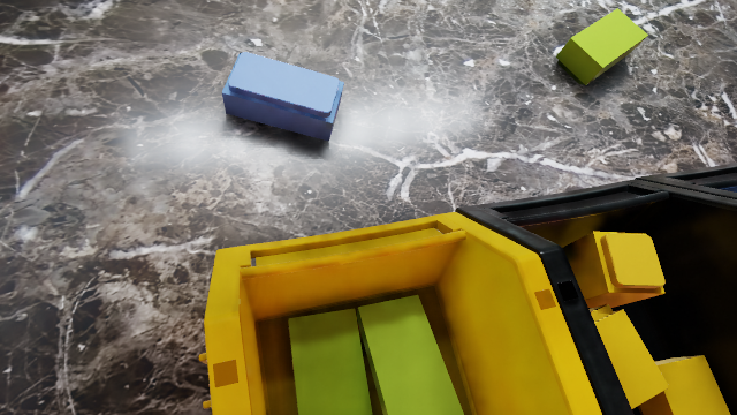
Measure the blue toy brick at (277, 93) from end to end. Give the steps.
Actual span ~ 6.2 cm
Endpoints: (226, 80), (337, 110)
Span in the image = sqrt((337 - 226)**2 + (110 - 80)**2) = 115 px
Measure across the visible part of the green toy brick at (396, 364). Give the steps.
Actual span ~ 3.2 cm
Endpoints: (372, 371), (440, 352)
Span in the image = sqrt((440 - 372)**2 + (371 - 352)**2) = 71 px
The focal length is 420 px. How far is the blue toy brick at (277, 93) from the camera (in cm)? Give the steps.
Depth = focal length * actual span / span in the image = 420 * 6.2 / 115 = 22.6 cm
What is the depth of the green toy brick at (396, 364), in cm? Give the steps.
Depth = focal length * actual span / span in the image = 420 * 3.2 / 71 = 18.9 cm
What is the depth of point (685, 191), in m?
0.217
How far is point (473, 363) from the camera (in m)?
0.198
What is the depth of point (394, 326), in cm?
19.6
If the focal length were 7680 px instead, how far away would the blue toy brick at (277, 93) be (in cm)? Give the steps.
Depth = focal length * actual span / span in the image = 7680 * 6.2 / 115 = 414.1 cm
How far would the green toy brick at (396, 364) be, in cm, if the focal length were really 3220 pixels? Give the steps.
Depth = focal length * actual span / span in the image = 3220 * 3.2 / 71 = 145.1 cm
